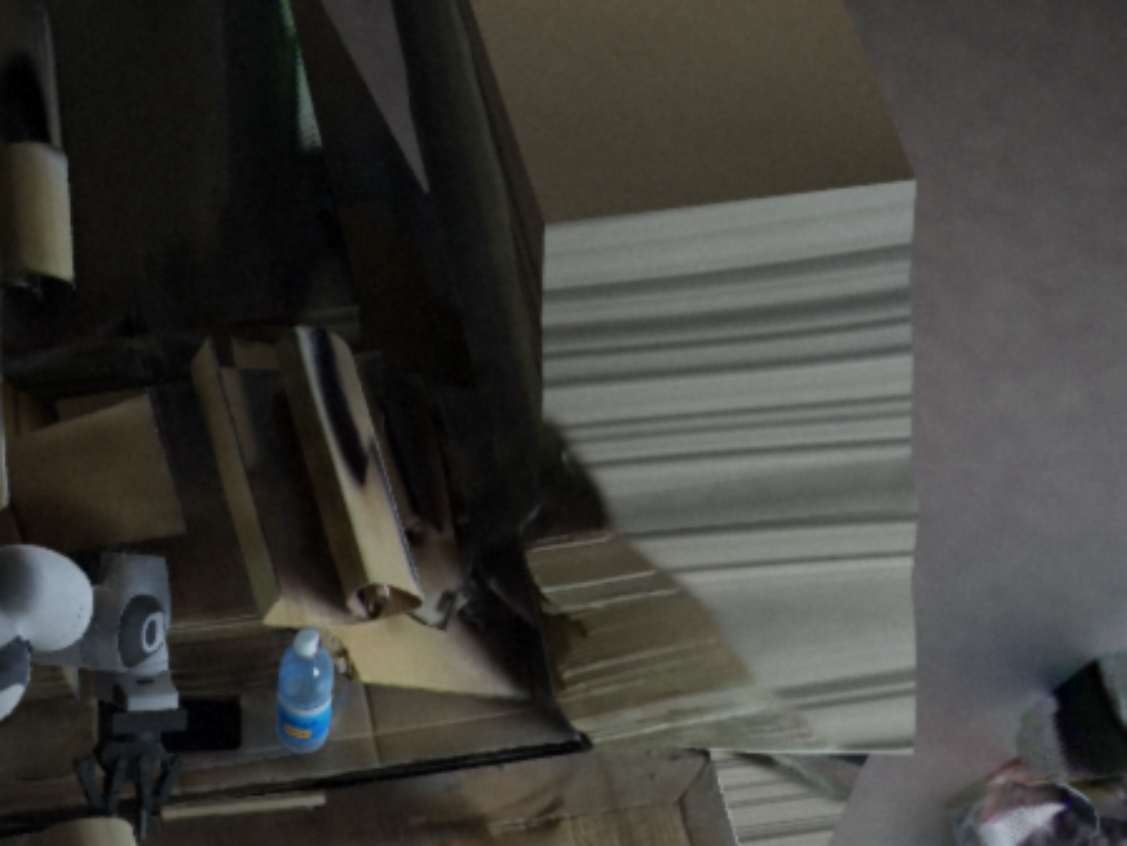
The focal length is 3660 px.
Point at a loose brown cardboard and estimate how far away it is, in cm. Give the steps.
Position in the image: (69, 475)
Edge pixels: (69, 419), (106, 546)
Span in pixels = √((106 − 69)² + (546 − 419)²) = 132 px
Real span ≈ 16.5 cm
Depth = focal length × real span ÷ span in pixels = 3660 × 16.5 ÷ 132 = 457.5 cm
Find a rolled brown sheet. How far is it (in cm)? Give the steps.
Position in the image: (284, 493)
Edge pixels: (226, 499), (379, 454)
Span in pixels = √((379 − 226)² + (499 − 454)²) = 159 px
Real span ≈ 19.7 cm
Depth = focal length × real span ÷ span in pixels = 3660 × 19.7 ÷ 159 = 453.5 cm
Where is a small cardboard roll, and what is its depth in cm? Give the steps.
Position in the image: (28, 217)
Edge pixels: (33, 143), (36, 305)
Span in pixels = √((36 − 33)² + (305 − 143)²) = 162 px
Real span ≈ 19.9 cm
Depth = focal length × real span ÷ span in pixels = 3660 × 19.9 ÷ 162 = 449.6 cm
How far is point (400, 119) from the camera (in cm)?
586.2
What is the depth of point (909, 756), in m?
5.21
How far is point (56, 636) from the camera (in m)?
3.93
